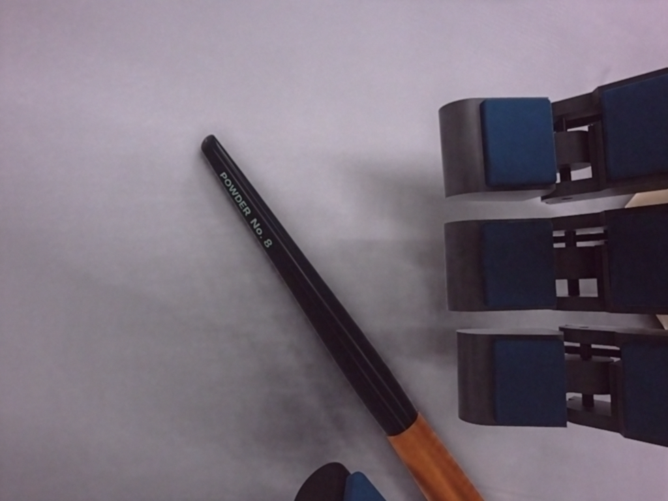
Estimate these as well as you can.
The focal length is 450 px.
Query: Between point (605, 340) and point (269, 187), which is nearer the lens? Format: JSON
Result: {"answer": "point (605, 340)"}
Query: In this image, which is closer: point (315, 479) or the makeup brush at (329, 318)? Format: JSON
Result: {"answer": "point (315, 479)"}
Query: How far does point (276, 158) lie from the point of view of this shot (cm)? Format: JSON
Result: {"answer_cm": 14.3}
Query: How much farther off is point (333, 433) than point (612, 237) (cm)? Format: JSON
Result: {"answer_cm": 2.5}
